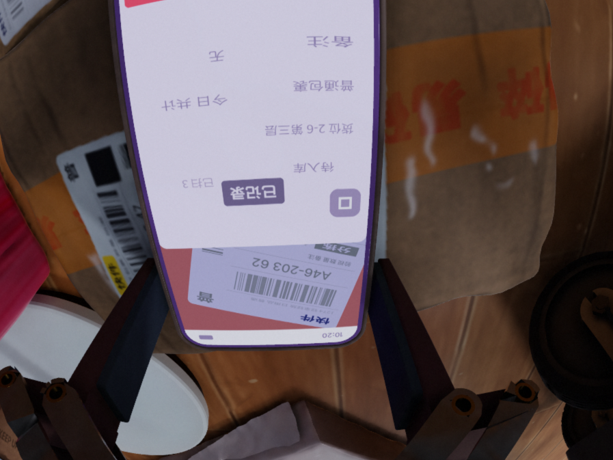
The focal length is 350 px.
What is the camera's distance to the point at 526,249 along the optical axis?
0.14m

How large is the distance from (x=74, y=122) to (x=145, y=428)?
44.0cm

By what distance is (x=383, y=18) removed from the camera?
8.1 centimetres

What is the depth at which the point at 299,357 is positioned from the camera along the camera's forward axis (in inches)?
14.46

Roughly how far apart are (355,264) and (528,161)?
8.4cm

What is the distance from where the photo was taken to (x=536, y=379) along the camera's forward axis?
0.44 m

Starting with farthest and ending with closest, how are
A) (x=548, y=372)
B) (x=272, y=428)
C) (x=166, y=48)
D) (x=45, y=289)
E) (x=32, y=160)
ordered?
(x=272, y=428)
(x=45, y=289)
(x=548, y=372)
(x=32, y=160)
(x=166, y=48)

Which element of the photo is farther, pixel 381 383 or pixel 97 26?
pixel 381 383

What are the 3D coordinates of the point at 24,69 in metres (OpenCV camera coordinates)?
(-0.110, -0.064, 0.094)

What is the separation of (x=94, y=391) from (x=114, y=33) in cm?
9.9

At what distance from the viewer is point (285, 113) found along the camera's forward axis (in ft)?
0.31

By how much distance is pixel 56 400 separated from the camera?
0.06 metres

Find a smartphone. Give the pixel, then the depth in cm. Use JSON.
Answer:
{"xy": [271, 94], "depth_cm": 9.1}

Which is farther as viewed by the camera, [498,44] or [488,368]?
[488,368]

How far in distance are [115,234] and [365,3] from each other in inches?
5.01

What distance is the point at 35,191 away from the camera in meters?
0.12

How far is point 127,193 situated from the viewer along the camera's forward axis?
123mm

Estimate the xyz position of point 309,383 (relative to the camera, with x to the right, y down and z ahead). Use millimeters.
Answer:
(5, 186, 394)
